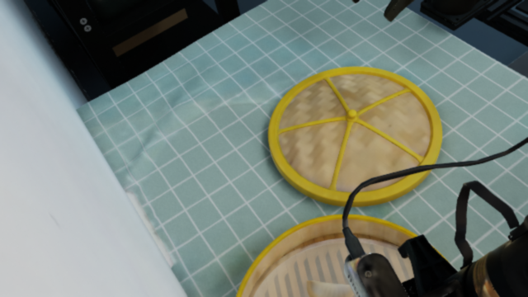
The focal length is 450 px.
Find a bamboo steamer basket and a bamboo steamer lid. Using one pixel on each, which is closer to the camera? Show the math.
Bamboo steamer basket: at (309, 229), depth ≈ 55.2 cm
Bamboo steamer lid: at (402, 131), depth ≈ 64.8 cm
Comparison: 55.2 < 64.8
Answer: bamboo steamer basket
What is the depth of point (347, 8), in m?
0.866
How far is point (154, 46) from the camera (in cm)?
191.6
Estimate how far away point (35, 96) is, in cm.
40.9
